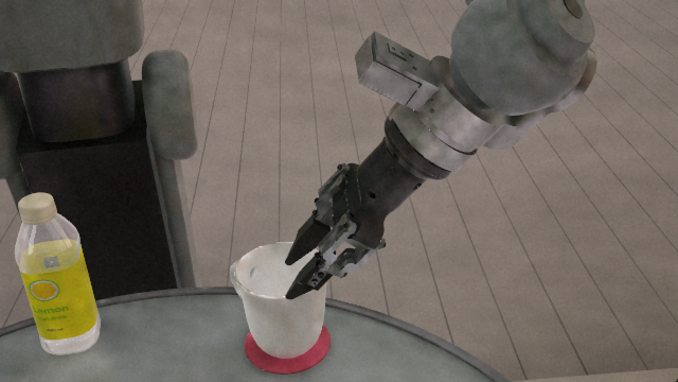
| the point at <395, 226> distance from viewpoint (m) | 2.34 |
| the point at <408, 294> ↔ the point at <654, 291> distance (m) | 0.68 |
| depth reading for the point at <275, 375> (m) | 0.75 |
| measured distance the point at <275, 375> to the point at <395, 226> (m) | 1.61 |
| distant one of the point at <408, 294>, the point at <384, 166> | point at <408, 294> |
